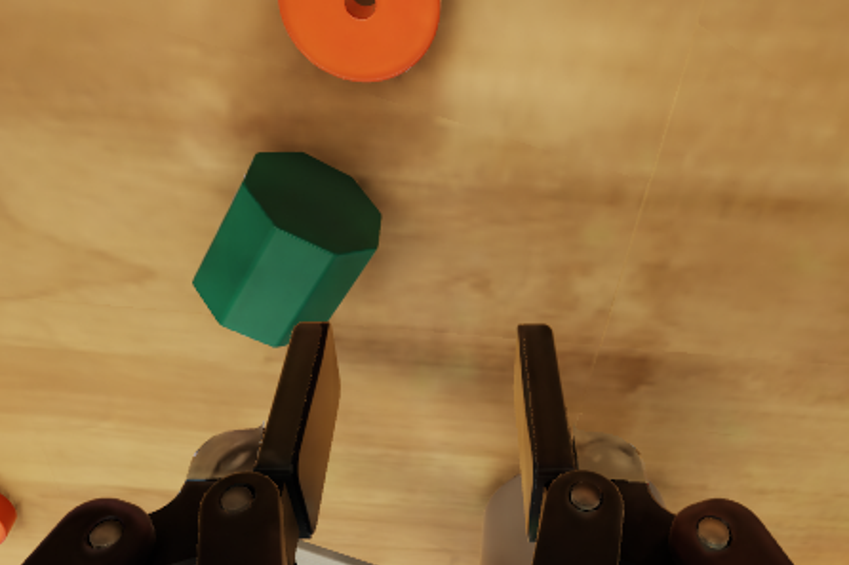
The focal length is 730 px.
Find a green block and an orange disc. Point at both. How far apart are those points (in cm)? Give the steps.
Green block: at (280, 244), depth ≈ 17.7 cm
Orange disc: at (353, 46), depth ≈ 17.5 cm
Difference across the image ≈ 5.0 cm
Depth difference = 17.7 - 17.5 = 0.2 cm
Straight-line distance = √(difference across the image² + depth difference²) = √(5.0² + 0.2²) = 5.0 cm
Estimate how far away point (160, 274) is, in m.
0.23
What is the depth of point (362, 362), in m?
0.25
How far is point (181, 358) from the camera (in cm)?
25.3
